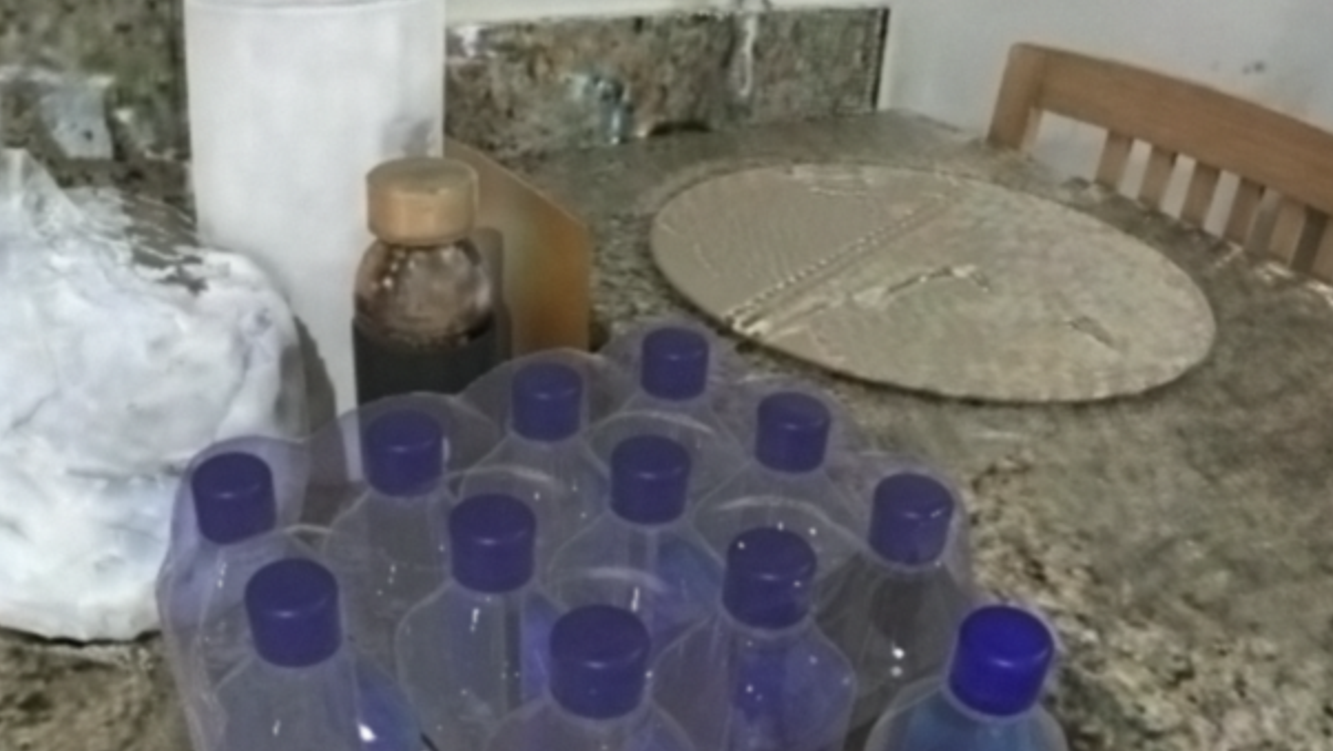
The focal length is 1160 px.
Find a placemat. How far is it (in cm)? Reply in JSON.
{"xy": [1063, 333], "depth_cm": 64.9}
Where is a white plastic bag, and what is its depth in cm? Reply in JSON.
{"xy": [80, 402], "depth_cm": 44.2}
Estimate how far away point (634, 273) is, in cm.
68.7
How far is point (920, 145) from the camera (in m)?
0.999
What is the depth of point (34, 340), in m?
0.430
